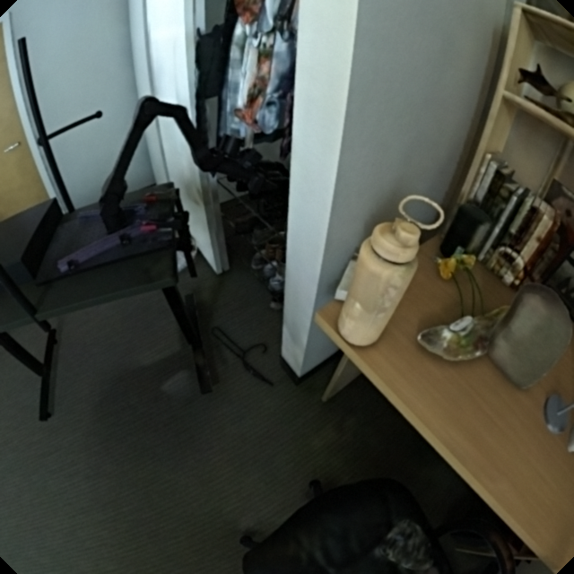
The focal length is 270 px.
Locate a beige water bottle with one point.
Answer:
(378,293)

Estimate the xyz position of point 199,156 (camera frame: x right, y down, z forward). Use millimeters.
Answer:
(-251, -374, 689)

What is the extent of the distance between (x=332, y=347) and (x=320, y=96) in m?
0.96

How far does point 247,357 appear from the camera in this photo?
4.245 ft

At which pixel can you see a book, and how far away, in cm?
[490,196], 58.6 cm

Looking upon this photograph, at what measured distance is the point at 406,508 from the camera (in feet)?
1.62

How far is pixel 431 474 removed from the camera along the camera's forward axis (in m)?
0.90

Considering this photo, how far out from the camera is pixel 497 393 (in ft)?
1.39

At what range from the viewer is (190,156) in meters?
1.13

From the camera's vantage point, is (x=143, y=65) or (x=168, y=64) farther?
(x=143, y=65)

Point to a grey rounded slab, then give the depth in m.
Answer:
(522, 328), 0.384 m

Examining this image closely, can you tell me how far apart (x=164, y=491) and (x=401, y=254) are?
123.0 cm

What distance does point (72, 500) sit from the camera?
690 millimetres

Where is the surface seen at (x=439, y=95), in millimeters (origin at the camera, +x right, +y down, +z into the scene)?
(356, -446, 450)

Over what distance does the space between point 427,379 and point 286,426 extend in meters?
0.80

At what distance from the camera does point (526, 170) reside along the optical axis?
0.59 metres

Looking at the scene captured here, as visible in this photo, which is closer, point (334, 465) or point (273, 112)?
point (273, 112)

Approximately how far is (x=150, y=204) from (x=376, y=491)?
42.30 inches

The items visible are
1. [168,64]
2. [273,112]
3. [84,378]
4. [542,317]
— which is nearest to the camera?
[542,317]

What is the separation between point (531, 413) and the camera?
1.252ft
